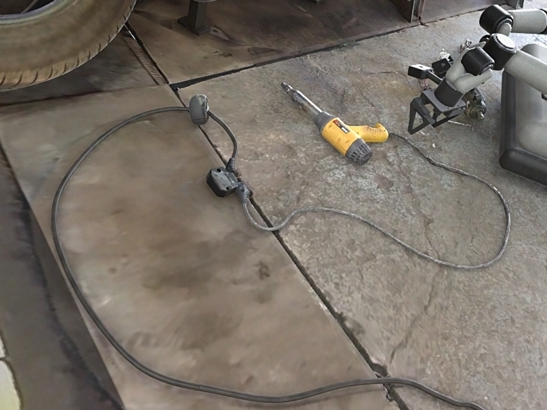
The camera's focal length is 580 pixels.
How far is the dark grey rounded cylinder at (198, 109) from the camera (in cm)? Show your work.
Real span: about 6.8 cm
Endpoints: (198, 94), (198, 125)
Span in the image = 125 - 94 = 31 px
Depth = focal length * real span / span in the image = 580 * 6.8 / 31 = 127.2 cm
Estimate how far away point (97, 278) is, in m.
0.957
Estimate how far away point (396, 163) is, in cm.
142.0
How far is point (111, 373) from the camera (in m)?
0.857
